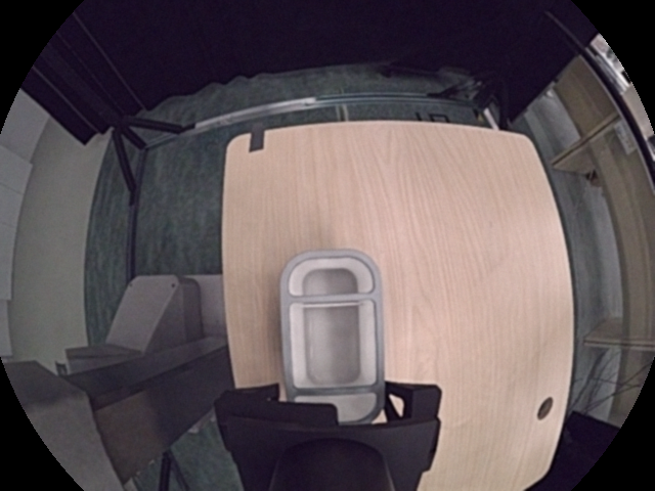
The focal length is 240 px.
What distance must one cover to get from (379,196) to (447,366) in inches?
9.94

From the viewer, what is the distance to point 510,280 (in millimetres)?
287

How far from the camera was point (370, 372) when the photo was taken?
0.205 meters

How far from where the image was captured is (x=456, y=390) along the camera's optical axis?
0.257 metres

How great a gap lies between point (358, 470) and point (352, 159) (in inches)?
13.29

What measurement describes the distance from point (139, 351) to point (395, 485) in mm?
590

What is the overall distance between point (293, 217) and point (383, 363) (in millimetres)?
211

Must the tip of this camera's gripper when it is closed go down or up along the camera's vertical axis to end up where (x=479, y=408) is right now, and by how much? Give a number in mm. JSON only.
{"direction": "down", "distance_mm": 119}

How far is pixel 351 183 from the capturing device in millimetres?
317

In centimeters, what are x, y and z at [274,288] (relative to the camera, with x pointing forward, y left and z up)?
(28.9, 6.6, -5.4)

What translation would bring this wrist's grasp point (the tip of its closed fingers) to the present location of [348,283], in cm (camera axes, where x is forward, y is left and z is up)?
(10.4, -2.4, 8.0)

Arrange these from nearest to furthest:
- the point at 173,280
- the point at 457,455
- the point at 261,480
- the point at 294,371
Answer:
the point at 261,480, the point at 294,371, the point at 457,455, the point at 173,280

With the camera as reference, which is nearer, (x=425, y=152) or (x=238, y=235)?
(x=238, y=235)

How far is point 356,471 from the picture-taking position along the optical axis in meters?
0.063

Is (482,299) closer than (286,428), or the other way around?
(286,428)

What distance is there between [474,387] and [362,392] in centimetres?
22.8

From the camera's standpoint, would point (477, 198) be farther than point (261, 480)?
Yes

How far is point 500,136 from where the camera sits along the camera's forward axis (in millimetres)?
341

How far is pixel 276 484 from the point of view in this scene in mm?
60

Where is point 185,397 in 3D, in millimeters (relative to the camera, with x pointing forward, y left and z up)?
(286, 232, -249)

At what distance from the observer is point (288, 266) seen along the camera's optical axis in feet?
0.593

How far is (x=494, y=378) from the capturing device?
25.7cm

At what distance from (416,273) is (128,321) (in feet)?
2.250

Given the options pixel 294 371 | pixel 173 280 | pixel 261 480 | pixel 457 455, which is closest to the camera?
pixel 261 480

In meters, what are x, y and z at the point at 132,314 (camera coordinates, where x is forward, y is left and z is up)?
(0.472, 0.526, -0.186)

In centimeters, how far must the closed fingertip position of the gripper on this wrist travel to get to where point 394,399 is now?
13.6

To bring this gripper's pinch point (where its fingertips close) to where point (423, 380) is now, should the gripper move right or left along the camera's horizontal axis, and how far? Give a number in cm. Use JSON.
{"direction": "right", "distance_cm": 12.4}
